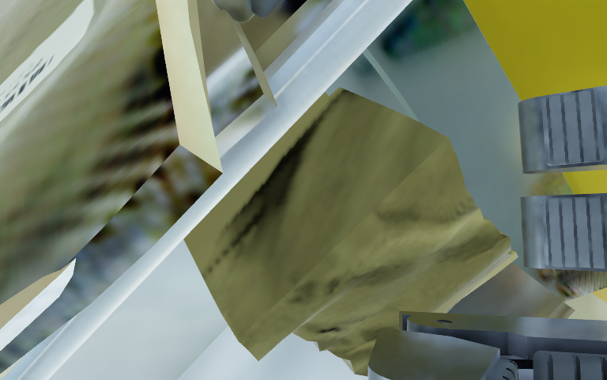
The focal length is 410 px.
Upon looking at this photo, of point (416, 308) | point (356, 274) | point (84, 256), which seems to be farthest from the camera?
point (416, 308)

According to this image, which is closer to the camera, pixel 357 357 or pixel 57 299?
pixel 57 299

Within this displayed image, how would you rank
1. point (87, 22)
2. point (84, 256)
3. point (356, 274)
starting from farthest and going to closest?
point (356, 274) > point (87, 22) > point (84, 256)

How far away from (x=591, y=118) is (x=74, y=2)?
0.149 meters

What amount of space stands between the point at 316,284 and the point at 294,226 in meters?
0.042

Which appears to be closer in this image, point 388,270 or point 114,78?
point 114,78

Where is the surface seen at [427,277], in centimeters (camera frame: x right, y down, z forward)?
(9.9, 7.0, 32.9)

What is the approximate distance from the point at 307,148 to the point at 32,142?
0.240m

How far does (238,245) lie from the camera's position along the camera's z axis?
309mm

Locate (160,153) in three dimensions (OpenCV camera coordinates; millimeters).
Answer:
(-18, -5, 52)

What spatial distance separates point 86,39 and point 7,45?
73 mm

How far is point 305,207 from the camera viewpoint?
283 mm

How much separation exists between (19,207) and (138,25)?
0.117 ft

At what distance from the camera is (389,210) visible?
255mm

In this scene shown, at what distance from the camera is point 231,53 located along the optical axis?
0.292 ft

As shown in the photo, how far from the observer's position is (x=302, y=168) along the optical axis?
0.986 feet

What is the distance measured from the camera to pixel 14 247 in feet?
0.215

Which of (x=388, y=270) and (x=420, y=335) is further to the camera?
(x=388, y=270)

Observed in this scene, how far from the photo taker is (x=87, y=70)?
0.216ft

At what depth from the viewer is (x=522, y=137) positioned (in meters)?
0.131

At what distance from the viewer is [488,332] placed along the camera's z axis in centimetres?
6.6

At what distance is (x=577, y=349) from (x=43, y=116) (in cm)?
9.5

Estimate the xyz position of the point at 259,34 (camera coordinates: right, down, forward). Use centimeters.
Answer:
(-1.1, -3.9, 10.4)
